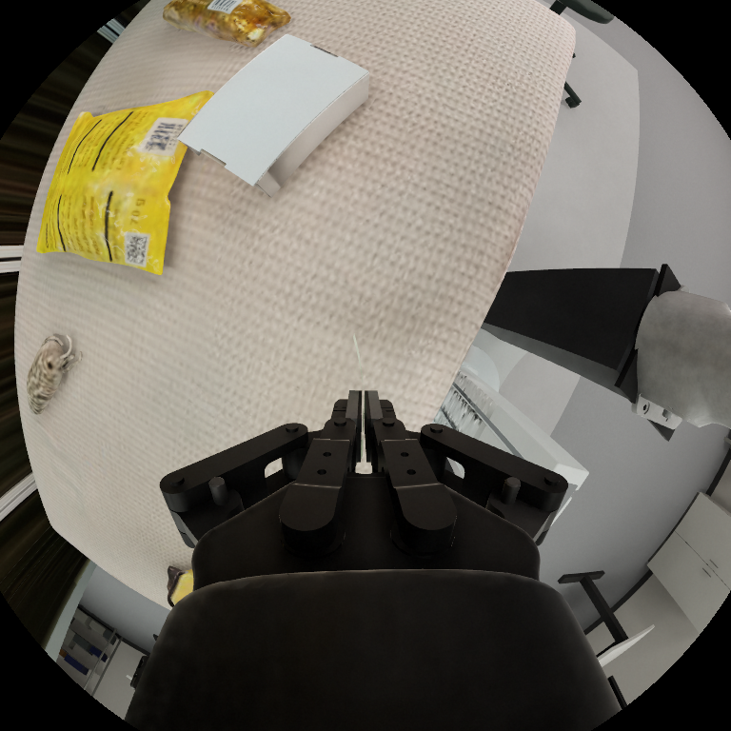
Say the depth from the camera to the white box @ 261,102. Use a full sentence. The range from the camera to the white box @ 261,102 is 0.146 metres.
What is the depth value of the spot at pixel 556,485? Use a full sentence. Seen from the camera, the spot at pixel 556,485 lies at a depth of 0.070 metres.
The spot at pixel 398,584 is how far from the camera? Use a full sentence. The depth at the spot at pixel 398,584 is 0.024 metres.
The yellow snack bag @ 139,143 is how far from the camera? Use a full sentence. The estimated depth of the yellow snack bag @ 139,143 from the camera is 0.146 metres.
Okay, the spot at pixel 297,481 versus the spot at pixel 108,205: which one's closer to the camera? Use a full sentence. Between the spot at pixel 297,481 and the spot at pixel 108,205, the lens is nearest to the spot at pixel 297,481.
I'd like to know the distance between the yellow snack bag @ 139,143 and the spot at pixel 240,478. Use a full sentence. The estimated distance from the spot at pixel 240,478 to the yellow snack bag @ 139,143 is 0.276 metres.
